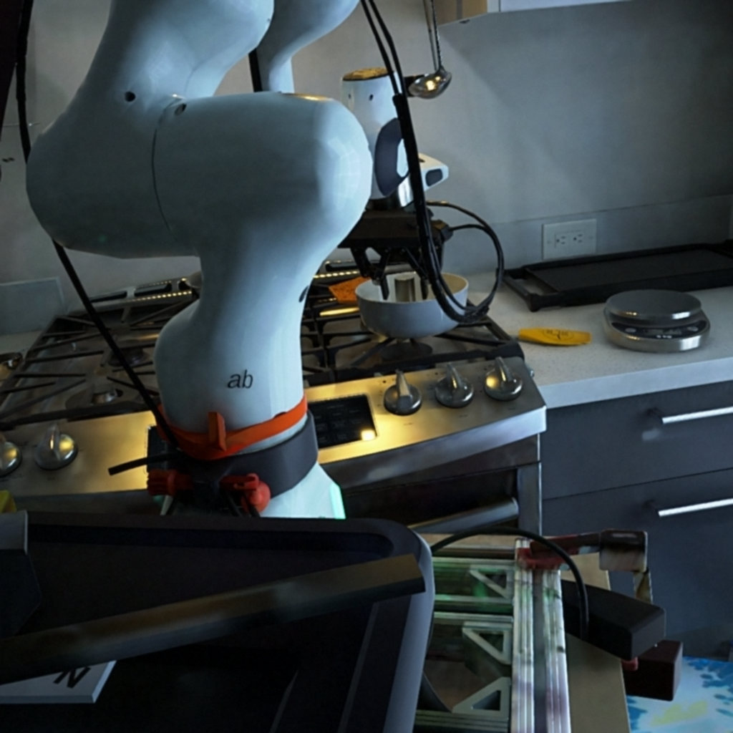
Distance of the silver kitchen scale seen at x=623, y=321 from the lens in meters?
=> 1.21 m
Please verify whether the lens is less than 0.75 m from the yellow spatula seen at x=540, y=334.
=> no
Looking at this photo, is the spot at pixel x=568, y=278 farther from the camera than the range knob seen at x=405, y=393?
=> yes
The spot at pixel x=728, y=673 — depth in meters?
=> 1.32 m
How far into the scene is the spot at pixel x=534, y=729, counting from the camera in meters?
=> 0.50 m
